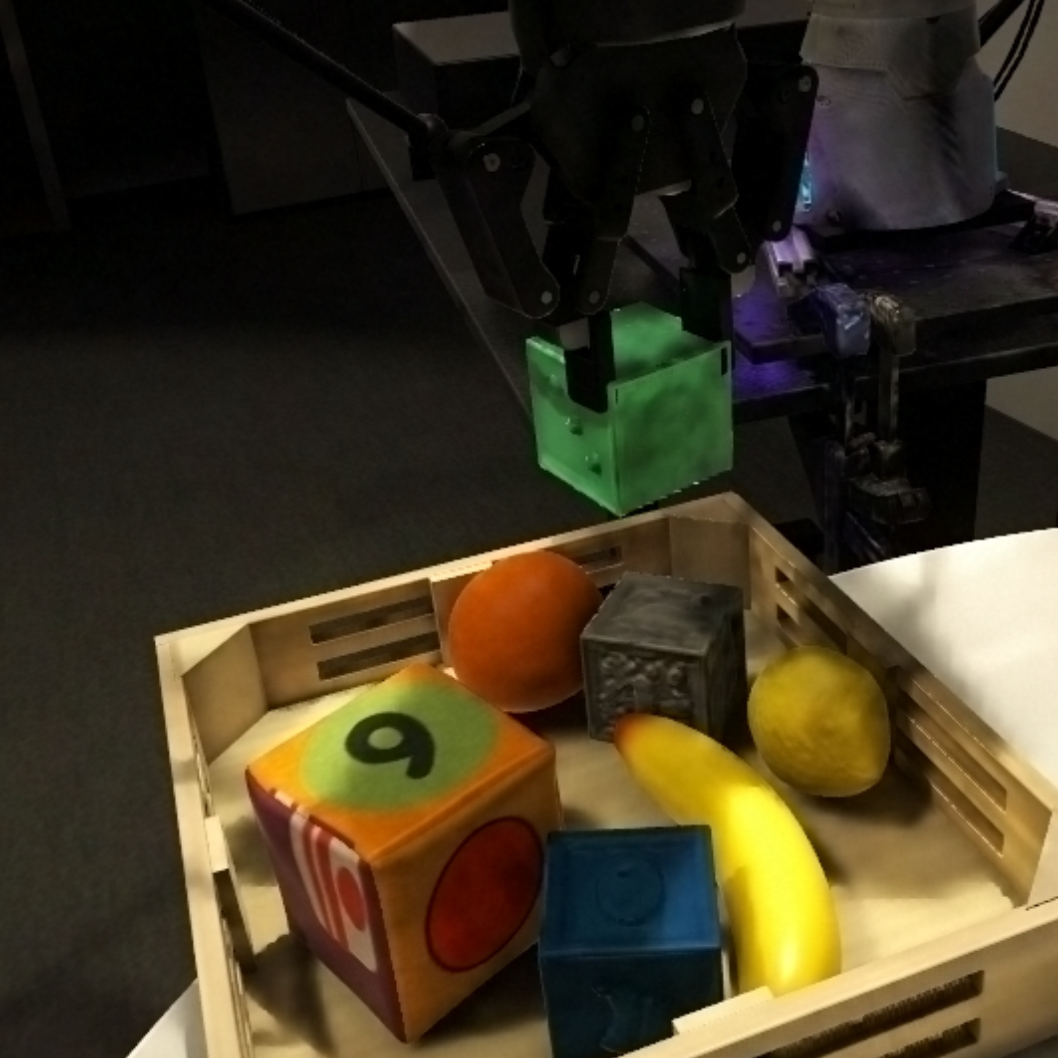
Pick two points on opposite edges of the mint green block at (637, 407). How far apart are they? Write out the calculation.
Physical span ≈ 7.5 cm
Endpoints: (534, 419), (731, 397)
Span in the image = √((731 − 534)² + (419 − 397)²) = 198 px
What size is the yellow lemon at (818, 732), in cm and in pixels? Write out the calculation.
Physical span ≈ 5.7 cm
Endpoints: (818, 646), (818, 794)
Span in the image = 794 − 646 = 148 px
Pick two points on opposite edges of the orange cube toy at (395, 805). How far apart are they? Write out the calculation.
Physical span ≈ 10.6 cm
Endpoints: (323, 717), (517, 955)
Span in the image = √((517 − 323)² + (955 − 717)²) = 307 px
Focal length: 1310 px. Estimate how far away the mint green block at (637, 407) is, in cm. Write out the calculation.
Depth = focal length × physical span / span in the image = 1310 × 7.5 / 198 = 49.6 cm
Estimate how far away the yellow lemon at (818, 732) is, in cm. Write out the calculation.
Depth = focal length × physical span / span in the image = 1310 × 5.7 / 148 = 50.5 cm
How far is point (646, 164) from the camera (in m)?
0.422
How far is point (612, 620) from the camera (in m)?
0.551
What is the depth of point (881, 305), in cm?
75.3
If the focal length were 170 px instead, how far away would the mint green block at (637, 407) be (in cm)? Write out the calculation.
Depth = focal length × physical span / span in the image = 170 × 7.5 / 198 = 6.4 cm
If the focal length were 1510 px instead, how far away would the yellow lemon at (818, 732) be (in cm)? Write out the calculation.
Depth = focal length × physical span / span in the image = 1510 × 5.7 / 148 = 58.2 cm
